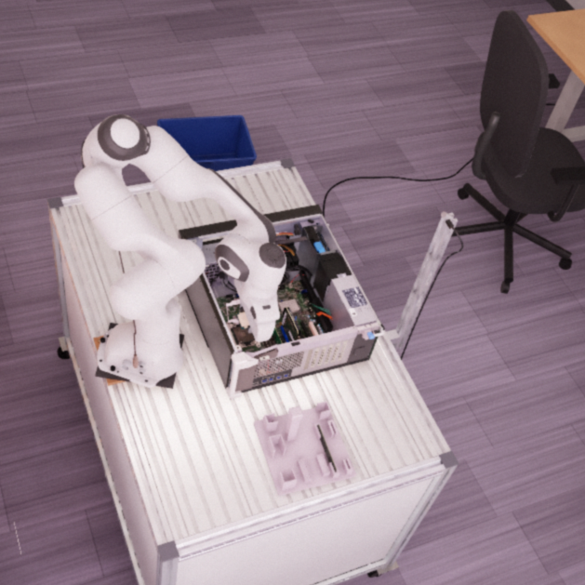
Say the depth of the parts holder tray at <284, 453>.
7.0 ft

Which is more close to camera, the surface at <391, 250> or the surface at <409, 584>?
the surface at <409, 584>

depth from camera for the surface at <535, 304>
12.2 ft

Depth estimate for the surface at <133, 134>, please.
6.2 ft

camera to the surface at <1, 421> distance pls
9.8 ft

